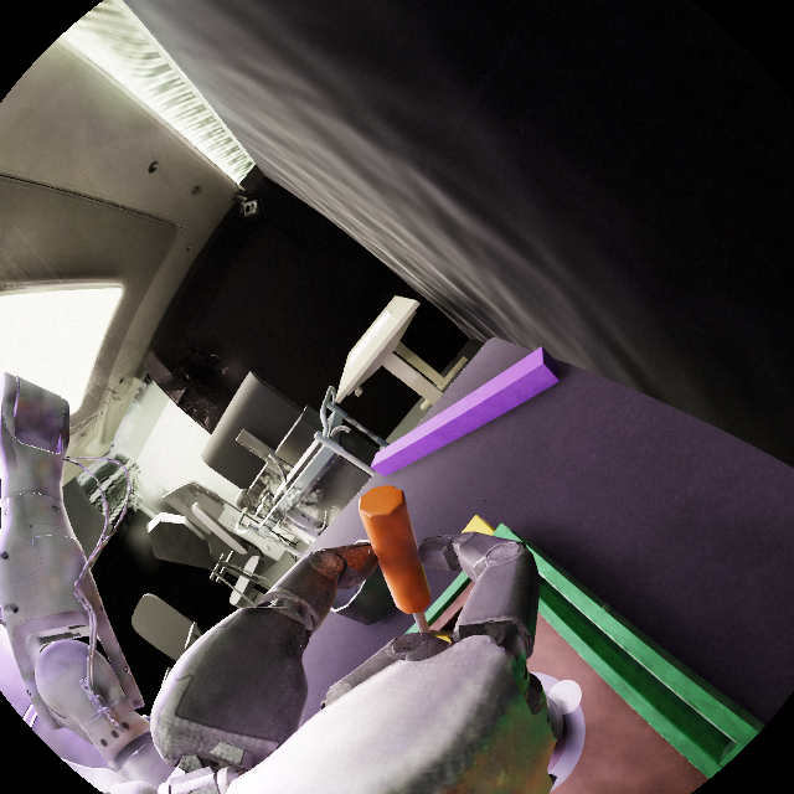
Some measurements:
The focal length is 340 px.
Along the viewing direction, how far away is the cart located at (272, 477)? A rough figure will do. 5 ft
the table located at (393, 329) or the purple bar located at (457, 417) nearer to camera the purple bar
Would the purple bar located at (457, 417) go between two walls 0.08 ft apart? (yes/no) no
